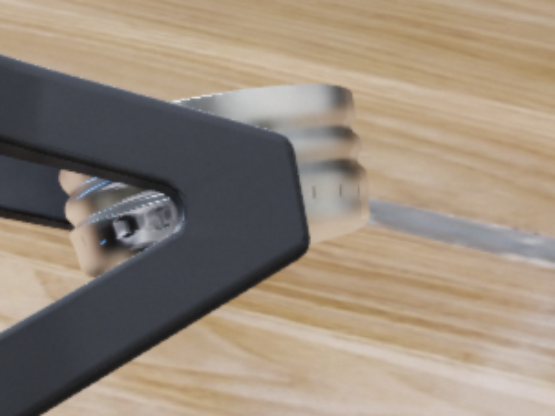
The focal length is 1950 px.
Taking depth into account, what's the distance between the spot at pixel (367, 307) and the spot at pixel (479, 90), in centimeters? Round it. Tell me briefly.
Looks like 16 cm.
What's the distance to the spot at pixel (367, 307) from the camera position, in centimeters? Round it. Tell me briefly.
Estimated at 63 cm.
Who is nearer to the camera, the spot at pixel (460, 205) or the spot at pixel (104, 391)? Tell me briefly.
The spot at pixel (104, 391), by the look of it.
